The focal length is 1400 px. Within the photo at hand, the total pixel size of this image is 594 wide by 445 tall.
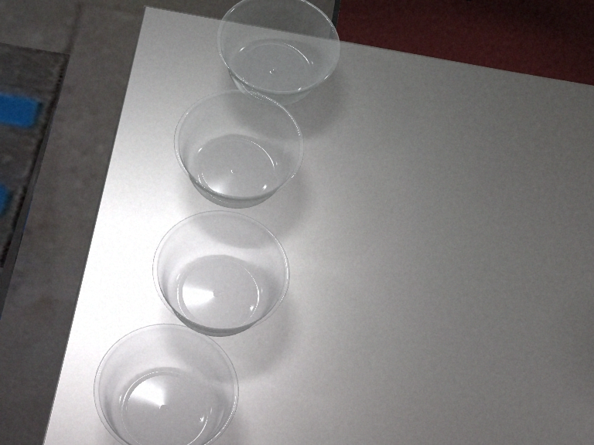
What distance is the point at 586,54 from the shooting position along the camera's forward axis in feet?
6.199

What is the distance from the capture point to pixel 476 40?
1878 millimetres

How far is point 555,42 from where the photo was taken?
6.209 feet

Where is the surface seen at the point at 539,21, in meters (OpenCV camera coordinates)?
(0.330, -0.274, 1.907)

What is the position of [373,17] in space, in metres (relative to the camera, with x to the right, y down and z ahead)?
(0.102, -0.275, 1.875)

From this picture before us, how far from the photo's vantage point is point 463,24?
188.8 centimetres

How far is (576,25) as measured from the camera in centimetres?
191.1

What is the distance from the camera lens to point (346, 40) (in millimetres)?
1851

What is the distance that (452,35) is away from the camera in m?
1.876

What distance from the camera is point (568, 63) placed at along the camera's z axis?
187.8 cm

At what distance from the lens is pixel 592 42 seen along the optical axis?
1900 millimetres

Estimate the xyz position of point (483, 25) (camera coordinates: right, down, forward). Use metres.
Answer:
(0.252, -0.267, 1.892)

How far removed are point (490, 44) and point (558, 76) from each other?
100 mm

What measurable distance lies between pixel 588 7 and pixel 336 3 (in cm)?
38.7

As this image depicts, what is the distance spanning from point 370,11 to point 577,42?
285mm

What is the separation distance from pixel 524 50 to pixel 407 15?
16.3 centimetres

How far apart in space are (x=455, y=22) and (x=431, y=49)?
0.061 m

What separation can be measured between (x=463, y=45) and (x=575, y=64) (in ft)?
0.500
